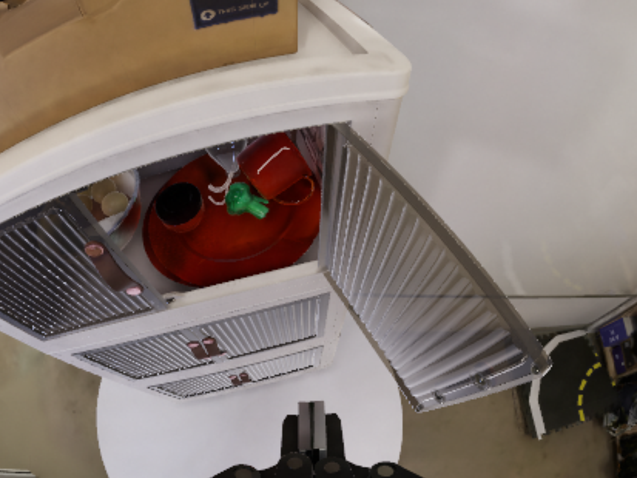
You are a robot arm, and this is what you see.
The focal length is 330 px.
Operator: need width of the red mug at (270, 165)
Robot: 7.1 cm.
